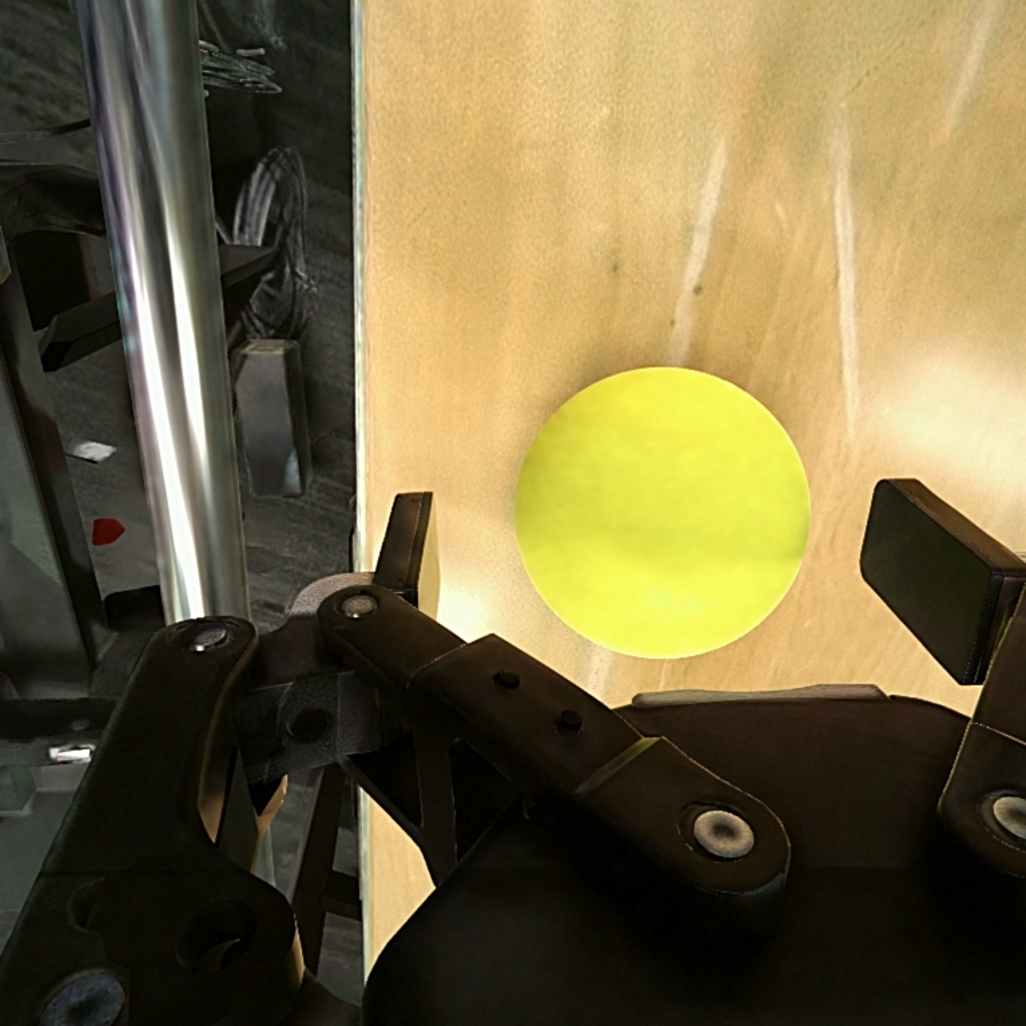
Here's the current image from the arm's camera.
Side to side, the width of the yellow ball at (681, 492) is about 6 centimetres.
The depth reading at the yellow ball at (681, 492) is 13 centimetres.
